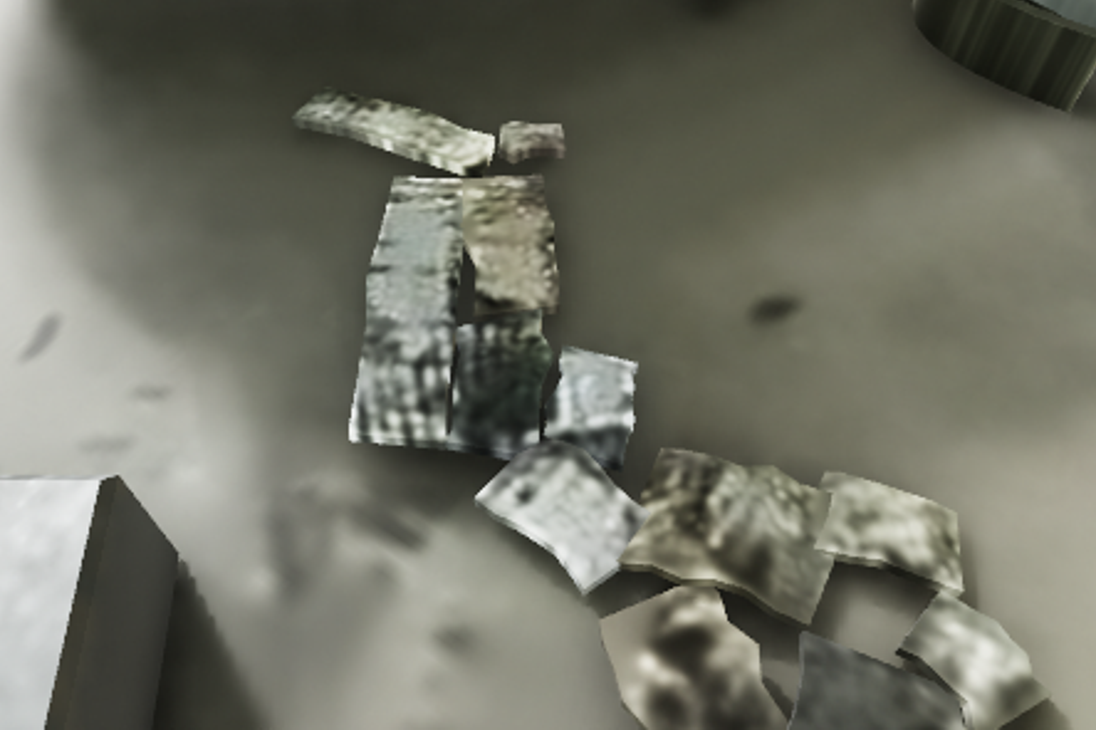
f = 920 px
**longest dimension the loose fragment @ column 567, row 496
Use cm. A rough figure will do.**
~3cm

**Width of the loose fragment @ column 567, row 496 please. Use cm. A rough figure will do.**
~2cm

